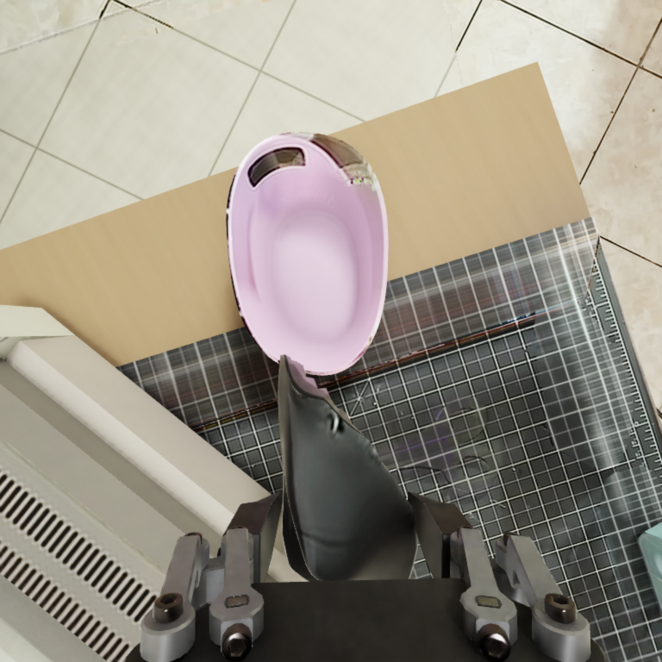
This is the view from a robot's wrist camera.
- proximity winner the lilac plastic tub at column 334, row 298 vs the point at column 165, row 454: The point at column 165, row 454.
- depth of the point at column 501, row 314: 332 millimeters.
- line length the point at column 501, row 314 to the lilac plastic tub at column 334, row 298: 134 millimeters.
- Distance (the point at column 71, row 633, the point at column 165, row 454): 102 millimeters.
- the point at column 627, row 415 distance from lens: 331 millimeters.
- the point at column 206, row 463 or the point at column 71, row 633 in front: The point at column 71, row 633.
